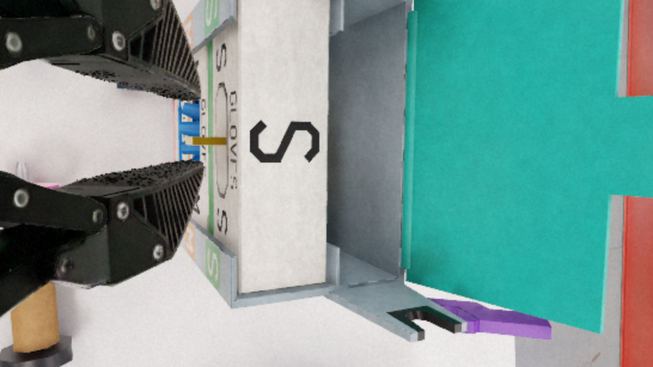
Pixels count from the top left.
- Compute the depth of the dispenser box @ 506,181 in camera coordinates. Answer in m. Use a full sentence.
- The depth of the dispenser box @ 506,181 is 0.21 m.
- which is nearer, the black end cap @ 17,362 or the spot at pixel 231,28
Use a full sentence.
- Of the black end cap @ 17,362 and the spot at pixel 231,28, the shallower in depth is the spot at pixel 231,28.
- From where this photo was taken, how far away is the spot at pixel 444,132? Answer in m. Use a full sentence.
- The camera sees the spot at pixel 444,132 at a depth of 0.23 m.
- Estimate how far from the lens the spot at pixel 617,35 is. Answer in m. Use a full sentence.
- In camera coordinates, the spot at pixel 617,35 has a depth of 0.17 m.
